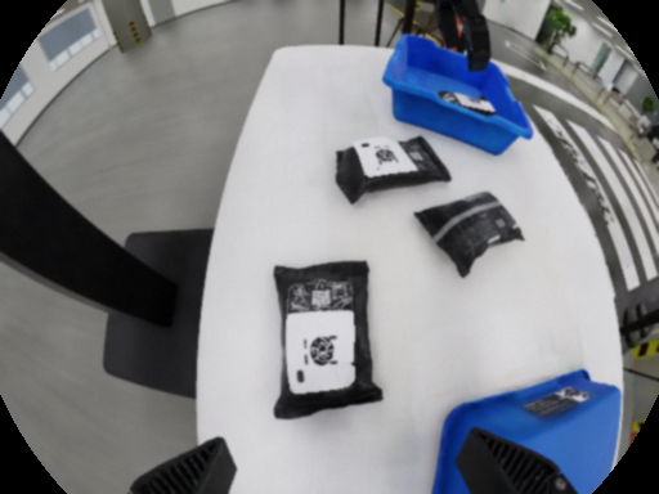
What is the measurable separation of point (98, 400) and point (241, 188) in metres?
1.460

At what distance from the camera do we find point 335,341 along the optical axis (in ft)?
0.602

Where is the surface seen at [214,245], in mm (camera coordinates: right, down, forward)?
(-127, -2, 254)

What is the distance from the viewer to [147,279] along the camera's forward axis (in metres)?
0.535

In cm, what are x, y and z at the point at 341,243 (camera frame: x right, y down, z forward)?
(1.3, -0.3, 25.5)

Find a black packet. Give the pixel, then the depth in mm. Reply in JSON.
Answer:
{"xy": [336, 290], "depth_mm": 208}

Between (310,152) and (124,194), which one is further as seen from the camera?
(124,194)

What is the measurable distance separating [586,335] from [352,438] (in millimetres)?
342

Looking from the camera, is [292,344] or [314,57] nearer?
[292,344]

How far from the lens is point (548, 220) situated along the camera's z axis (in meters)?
0.275

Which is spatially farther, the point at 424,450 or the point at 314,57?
the point at 314,57

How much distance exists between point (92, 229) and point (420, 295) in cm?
58.9

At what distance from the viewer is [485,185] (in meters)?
0.296

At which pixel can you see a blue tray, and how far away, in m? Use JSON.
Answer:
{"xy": [412, 63], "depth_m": 0.448}

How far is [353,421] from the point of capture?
18.0cm

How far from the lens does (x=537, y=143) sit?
360 millimetres

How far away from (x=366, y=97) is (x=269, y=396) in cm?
45.7

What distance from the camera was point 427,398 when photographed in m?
0.187

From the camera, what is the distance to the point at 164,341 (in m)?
0.610
